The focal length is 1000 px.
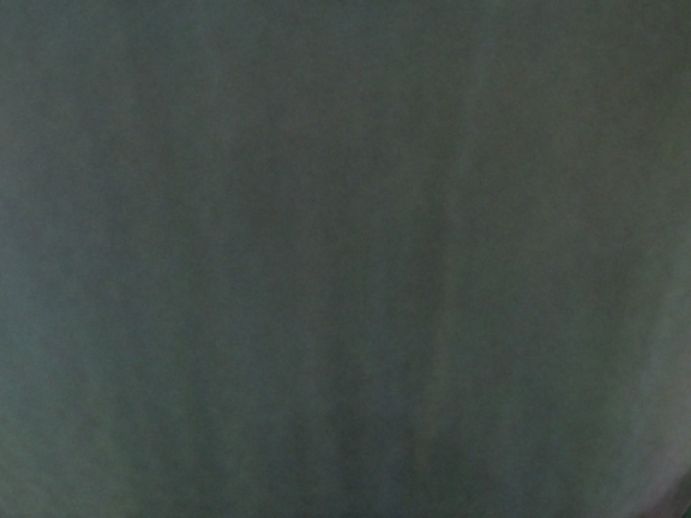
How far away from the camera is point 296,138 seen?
36 mm

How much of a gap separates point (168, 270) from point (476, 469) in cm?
1.9

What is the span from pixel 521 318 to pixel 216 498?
0.057 ft

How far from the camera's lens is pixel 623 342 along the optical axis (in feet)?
0.157

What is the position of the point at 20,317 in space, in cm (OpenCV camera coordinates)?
(-1.4, 0.3, 4.4)

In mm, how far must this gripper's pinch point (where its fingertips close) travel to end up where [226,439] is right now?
71

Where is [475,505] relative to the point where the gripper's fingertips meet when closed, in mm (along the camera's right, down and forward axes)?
(7, -13, -64)

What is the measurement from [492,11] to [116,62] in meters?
0.013

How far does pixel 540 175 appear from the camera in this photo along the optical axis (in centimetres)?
3.9

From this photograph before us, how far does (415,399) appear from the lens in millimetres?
45

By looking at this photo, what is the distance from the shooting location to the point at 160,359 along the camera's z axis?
44mm

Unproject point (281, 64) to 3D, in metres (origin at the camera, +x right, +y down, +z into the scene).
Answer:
(-0.002, -0.007, 0.035)

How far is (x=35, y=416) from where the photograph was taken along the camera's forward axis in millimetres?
49

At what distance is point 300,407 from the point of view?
45 millimetres

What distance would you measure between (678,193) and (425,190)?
0.042ft

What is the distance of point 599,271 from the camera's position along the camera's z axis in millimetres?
44

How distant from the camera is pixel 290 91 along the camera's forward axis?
1.39 inches

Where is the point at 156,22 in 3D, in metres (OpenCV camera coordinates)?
(-0.006, -0.008, 0.034)
